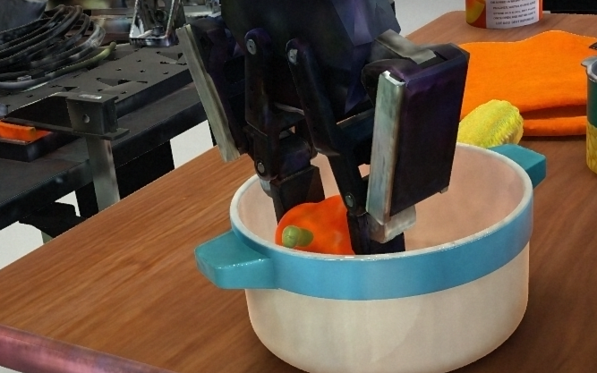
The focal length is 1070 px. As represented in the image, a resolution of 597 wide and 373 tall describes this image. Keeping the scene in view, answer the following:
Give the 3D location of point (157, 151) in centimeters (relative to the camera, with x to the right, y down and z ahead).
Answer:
(-11.9, -2.9, 89.6)

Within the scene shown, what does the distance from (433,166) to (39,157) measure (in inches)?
16.45

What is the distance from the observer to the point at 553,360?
42.2 centimetres

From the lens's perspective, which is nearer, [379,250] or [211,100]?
[379,250]

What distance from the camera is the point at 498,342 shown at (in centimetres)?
42.2

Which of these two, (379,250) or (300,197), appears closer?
(379,250)

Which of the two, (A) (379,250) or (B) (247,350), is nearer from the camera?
(A) (379,250)

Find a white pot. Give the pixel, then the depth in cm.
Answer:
[456, 303], 40.1 cm

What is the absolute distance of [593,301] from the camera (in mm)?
461

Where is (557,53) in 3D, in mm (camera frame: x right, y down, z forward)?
(176, -91, 736)

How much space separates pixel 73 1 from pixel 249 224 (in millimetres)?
588

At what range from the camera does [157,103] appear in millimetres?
815

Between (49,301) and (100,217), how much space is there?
0.100 metres

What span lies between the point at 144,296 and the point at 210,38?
0.143 m

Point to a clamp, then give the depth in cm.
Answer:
[31, 120], 72.9 cm

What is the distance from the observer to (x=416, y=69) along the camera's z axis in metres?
0.345

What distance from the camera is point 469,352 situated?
1.353 feet

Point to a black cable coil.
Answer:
[53,31]

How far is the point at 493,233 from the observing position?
398mm

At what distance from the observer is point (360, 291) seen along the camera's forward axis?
392mm
